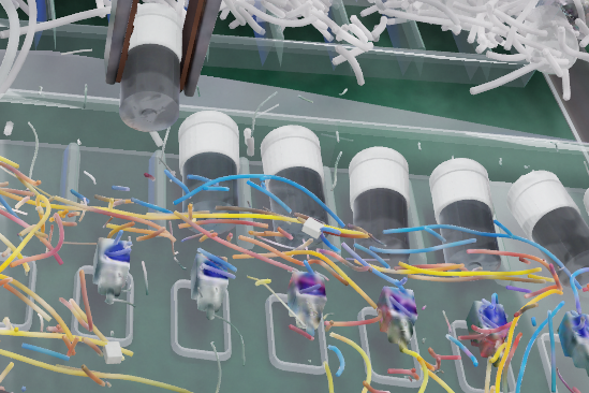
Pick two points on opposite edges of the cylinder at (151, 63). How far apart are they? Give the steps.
True size ~ 5.6 cm
Edges: (147, 132), (155, 3)
Size in the image = sqrt((155 - 147)**2 + (132 - 3)**2) = 129 px
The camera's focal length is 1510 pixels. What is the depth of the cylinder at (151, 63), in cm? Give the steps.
Distance = focal length * true size / size in the image = 1510 * 5.6 / 129 = 65.6 cm
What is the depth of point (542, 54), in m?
0.78
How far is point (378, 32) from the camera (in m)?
0.74
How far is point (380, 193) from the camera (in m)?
0.67
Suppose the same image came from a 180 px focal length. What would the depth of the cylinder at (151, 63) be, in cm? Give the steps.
Distance = focal length * true size / size in the image = 180 * 5.6 / 129 = 7.8 cm
